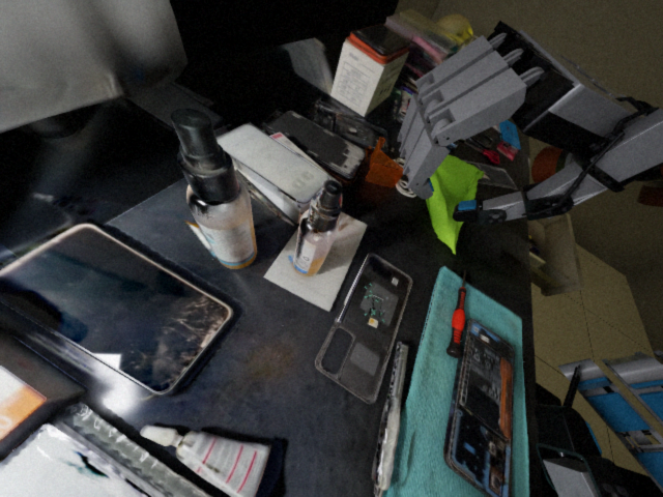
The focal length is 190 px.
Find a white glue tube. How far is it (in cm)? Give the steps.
Position in the image: (221, 454)
Endpoints: (176, 456), (263, 473)
Span in pixels = sqrt((263 - 176)^2 + (473 - 456)^2) = 89 px
Actual span: about 6.1 cm
Depth = focal length * actual span / span in pixels = 190 * 6.1 / 89 = 13.0 cm
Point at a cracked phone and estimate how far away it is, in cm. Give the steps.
Position in the image: (95, 274)
Endpoints: (29, 251), (201, 356)
Span in pixels = sqrt((201 - 29)^2 + (356 - 251)^2) = 202 px
Actual span: about 16.8 cm
Depth = focal length * actual span / span in pixels = 190 * 16.8 / 202 = 15.8 cm
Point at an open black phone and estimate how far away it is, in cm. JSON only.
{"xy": [491, 371], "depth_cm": 23.0}
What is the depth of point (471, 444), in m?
0.19
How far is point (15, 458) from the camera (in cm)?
11.4
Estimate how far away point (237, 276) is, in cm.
21.0
